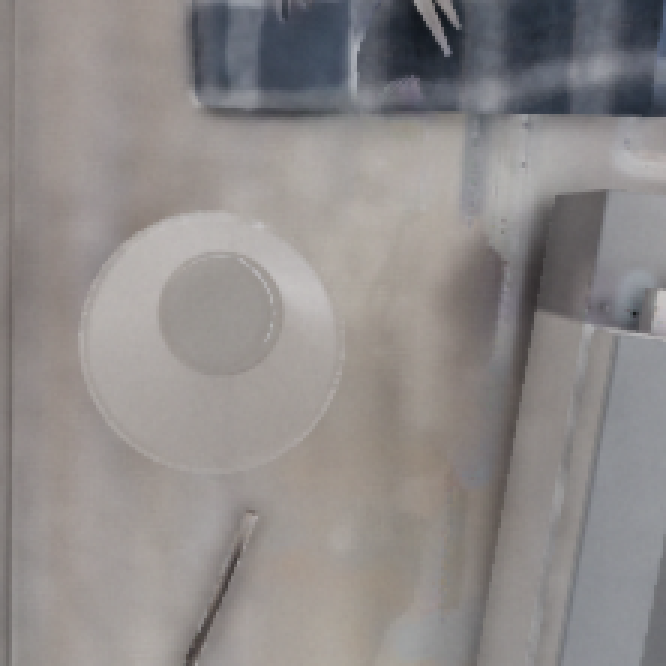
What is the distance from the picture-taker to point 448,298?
33.0cm

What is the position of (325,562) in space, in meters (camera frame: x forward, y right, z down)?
(0.337, -0.003, 0.086)

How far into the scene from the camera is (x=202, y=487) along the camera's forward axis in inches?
12.96

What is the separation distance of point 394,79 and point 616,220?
3.58 inches

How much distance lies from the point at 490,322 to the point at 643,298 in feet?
0.20

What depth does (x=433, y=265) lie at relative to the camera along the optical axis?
328 millimetres

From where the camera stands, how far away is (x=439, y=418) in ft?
1.10

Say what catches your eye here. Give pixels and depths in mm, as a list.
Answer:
- blue plaid towel (622,31): 321 mm
- clear plastic cup (211,382): 313 mm

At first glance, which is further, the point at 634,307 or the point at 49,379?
the point at 49,379

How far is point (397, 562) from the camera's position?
340 millimetres

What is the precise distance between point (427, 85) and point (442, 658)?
0.21 metres

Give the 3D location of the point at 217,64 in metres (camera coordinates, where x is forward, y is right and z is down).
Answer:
(0.308, -0.040, -0.093)

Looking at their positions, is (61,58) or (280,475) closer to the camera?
(61,58)

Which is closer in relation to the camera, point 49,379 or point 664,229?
point 664,229

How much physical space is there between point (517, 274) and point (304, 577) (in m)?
0.14

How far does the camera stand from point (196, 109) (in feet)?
1.03

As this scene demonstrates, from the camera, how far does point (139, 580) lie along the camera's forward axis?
1.086 ft

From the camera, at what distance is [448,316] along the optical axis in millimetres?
331
